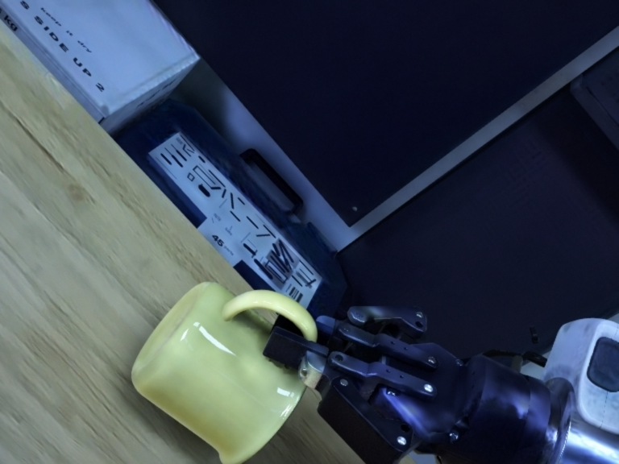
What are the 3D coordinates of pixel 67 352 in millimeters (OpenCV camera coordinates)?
(-157, 78, 542)

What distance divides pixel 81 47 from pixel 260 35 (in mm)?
259

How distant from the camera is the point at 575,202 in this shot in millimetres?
1160

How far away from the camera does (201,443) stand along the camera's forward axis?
579mm

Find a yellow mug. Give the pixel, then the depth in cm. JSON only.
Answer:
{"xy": [201, 353], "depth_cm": 50.5}

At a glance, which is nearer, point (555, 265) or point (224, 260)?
point (224, 260)

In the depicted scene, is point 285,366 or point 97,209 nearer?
point 285,366

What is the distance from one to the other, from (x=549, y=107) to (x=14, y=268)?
78.5cm

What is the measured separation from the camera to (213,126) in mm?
1279

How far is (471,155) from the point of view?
1.175m

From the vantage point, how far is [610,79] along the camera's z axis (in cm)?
107.5

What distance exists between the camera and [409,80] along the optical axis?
3.598ft

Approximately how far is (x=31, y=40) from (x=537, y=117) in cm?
64.7

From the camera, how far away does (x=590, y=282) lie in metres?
1.205

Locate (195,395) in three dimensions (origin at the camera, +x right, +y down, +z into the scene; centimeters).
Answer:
(-6.9, 9.9, 51.0)

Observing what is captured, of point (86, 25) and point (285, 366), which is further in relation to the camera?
point (86, 25)

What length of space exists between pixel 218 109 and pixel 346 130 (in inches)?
8.99

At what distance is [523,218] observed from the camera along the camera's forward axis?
1.193 meters
